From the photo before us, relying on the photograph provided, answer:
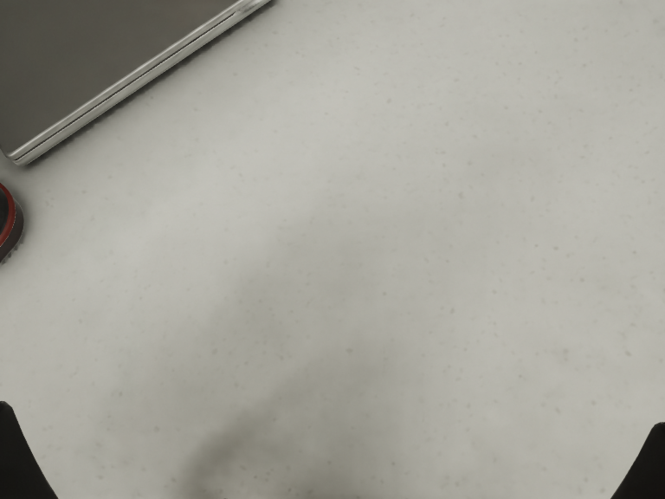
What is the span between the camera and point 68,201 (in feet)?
0.998

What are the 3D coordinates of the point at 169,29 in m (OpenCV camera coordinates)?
(-0.081, -0.110, 0.303)

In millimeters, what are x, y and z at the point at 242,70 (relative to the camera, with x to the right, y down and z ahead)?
(-47, -93, 315)

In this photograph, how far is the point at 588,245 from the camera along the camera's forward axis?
26.6 centimetres

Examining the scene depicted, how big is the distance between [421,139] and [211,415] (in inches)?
6.27

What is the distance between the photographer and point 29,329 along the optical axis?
0.939 feet

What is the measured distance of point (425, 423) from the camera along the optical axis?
0.828 ft

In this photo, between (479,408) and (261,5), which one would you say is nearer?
(479,408)

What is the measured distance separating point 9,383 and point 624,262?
0.281m

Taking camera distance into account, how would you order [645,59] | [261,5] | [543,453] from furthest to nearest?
[261,5] > [645,59] > [543,453]

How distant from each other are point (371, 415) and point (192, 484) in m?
0.081

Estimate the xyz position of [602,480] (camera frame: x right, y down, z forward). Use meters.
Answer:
(0.106, 0.091, 0.238)

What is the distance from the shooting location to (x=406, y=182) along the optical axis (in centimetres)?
28.5

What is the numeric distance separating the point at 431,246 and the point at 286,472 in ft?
0.381

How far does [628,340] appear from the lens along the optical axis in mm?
252

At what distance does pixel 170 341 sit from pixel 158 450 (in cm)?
4.7

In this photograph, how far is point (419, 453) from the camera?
24.9 cm

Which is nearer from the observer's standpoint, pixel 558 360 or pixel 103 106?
pixel 558 360

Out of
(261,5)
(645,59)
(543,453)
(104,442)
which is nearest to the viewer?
(543,453)

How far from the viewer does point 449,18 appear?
0.309 metres

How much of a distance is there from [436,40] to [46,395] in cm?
25.2

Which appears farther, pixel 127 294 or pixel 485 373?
pixel 127 294

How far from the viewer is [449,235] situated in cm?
27.5
